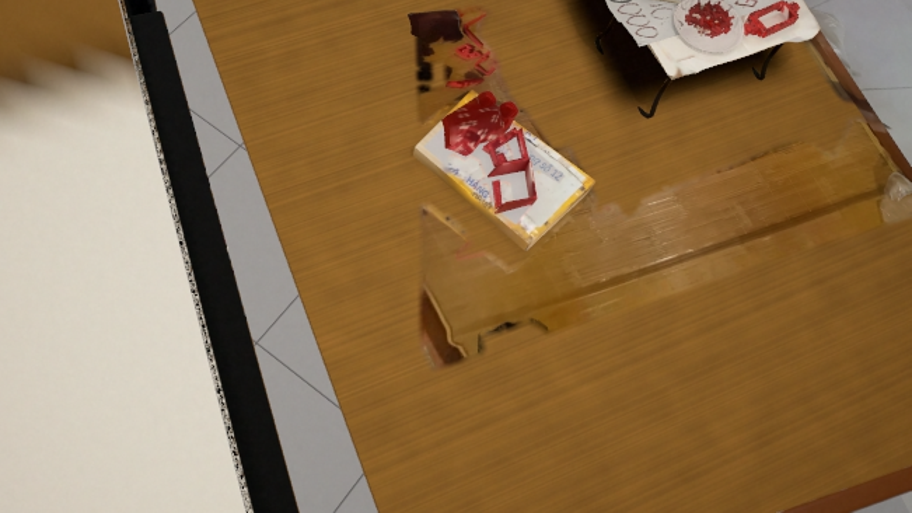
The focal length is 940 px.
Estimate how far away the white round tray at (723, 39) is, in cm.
239.8
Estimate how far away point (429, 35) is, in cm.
258.7
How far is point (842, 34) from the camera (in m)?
3.223
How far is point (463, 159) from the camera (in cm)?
237.8
